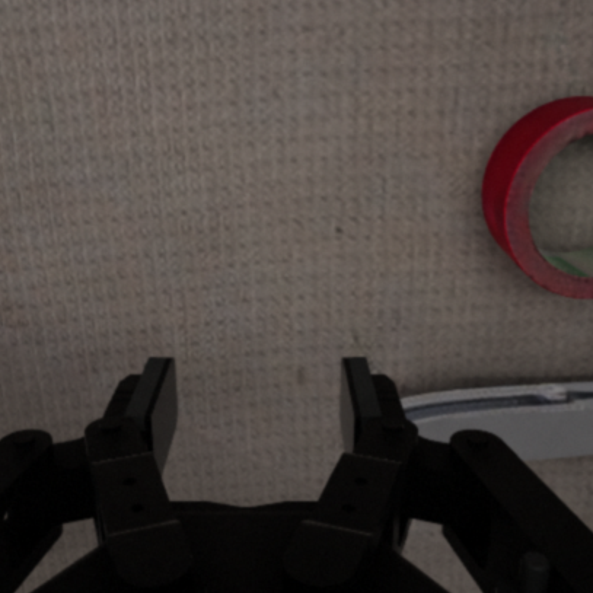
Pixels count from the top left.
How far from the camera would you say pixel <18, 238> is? 42.9 cm.
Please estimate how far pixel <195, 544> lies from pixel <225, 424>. 33.8 cm.
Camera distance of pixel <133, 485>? 14.4 cm.
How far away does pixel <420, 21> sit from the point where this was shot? 39.6 cm.
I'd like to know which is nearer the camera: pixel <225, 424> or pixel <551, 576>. Pixel <551, 576>.
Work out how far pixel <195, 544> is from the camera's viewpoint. 13.8 cm.
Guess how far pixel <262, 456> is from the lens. 48.1 cm.
